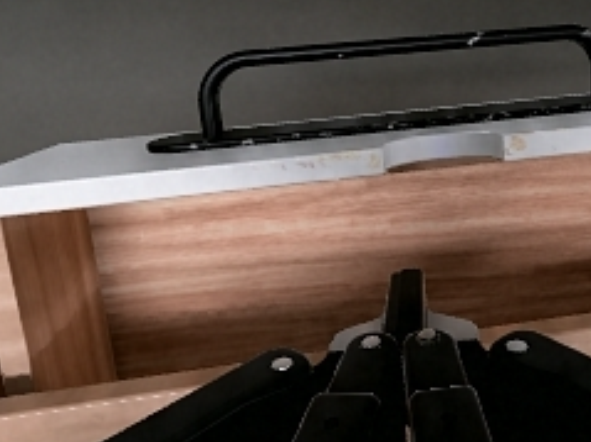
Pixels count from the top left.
Prompt: Need depth of the spot at x=248, y=230 from the camera.
A) 47.3 centimeters
B) 26.0 centimeters
Response: B) 26.0 centimeters

Prompt: How far is the spot at x=134, y=181 located from the spot at x=50, y=23?
A) 63.5 centimeters
B) 38.2 centimeters
C) 23.0 centimeters
D) 13.8 centimeters
Response: C) 23.0 centimeters

Prompt: whether the spot at x=16, y=43 is farther from the viewer than the spot at x=97, y=223
A) No
B) Yes
Response: B) Yes

Prompt: Say the depth of the spot at x=134, y=181.
A) 5.8 centimeters
B) 10.2 centimeters
C) 18.1 centimeters
D) 32.0 centimeters
Response: C) 18.1 centimeters

